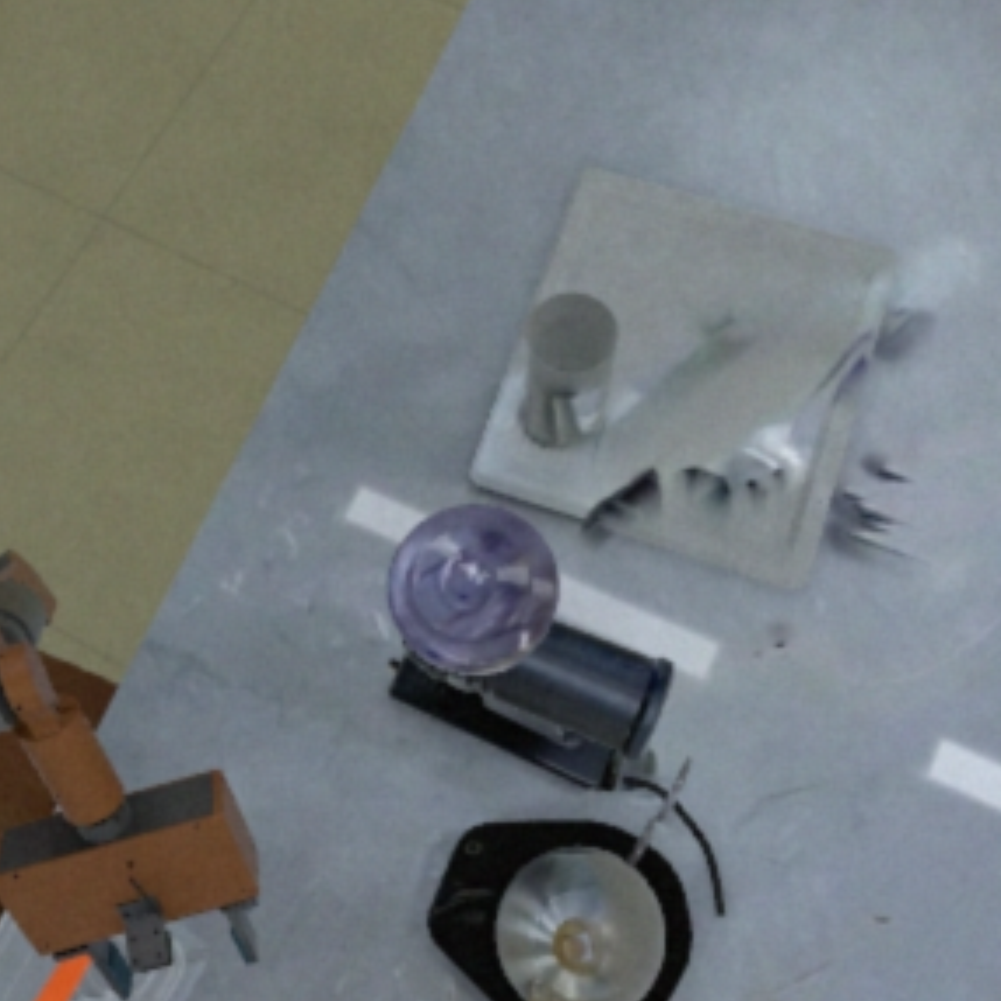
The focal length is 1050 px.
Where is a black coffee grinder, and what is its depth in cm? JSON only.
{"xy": [572, 712], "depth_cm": 82.6}
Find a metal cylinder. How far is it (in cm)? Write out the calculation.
Location: (558, 393)
Edges: (572, 290), (572, 436)
Size in the image = 436 - 290 = 146 px
True size ~ 15.2 cm
Depth = focal length * true size / size in the image = 1050 * 15.2 / 146 = 109.3 cm
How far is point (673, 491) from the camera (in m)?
1.081
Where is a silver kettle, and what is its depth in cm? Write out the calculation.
Location: (628, 876)
Edges: (501, 904), (664, 936)
Size in the image = sqrt((664 - 501)**2 + (936 - 904)**2) = 166 px
True size ~ 13.9 cm
Depth = focal length * true size / size in the image = 1050 * 13.9 / 166 = 87.9 cm
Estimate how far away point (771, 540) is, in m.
1.058
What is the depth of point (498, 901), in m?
0.971
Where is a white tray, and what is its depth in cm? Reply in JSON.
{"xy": [729, 393], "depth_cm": 110.3}
